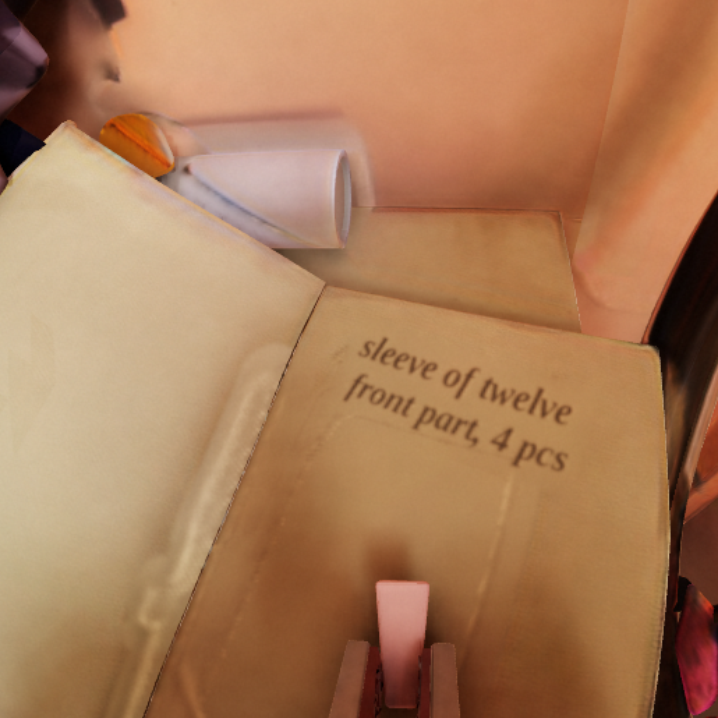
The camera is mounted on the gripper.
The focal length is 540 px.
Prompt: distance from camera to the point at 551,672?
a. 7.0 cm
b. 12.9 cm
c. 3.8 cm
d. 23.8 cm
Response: b

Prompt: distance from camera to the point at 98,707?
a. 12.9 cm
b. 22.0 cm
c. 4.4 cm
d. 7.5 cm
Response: a

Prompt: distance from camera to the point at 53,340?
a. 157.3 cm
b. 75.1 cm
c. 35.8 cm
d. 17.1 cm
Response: d

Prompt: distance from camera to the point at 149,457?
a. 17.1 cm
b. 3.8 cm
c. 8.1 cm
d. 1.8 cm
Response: a

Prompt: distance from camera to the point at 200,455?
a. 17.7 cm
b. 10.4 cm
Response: a

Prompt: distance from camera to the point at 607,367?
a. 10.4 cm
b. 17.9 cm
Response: b

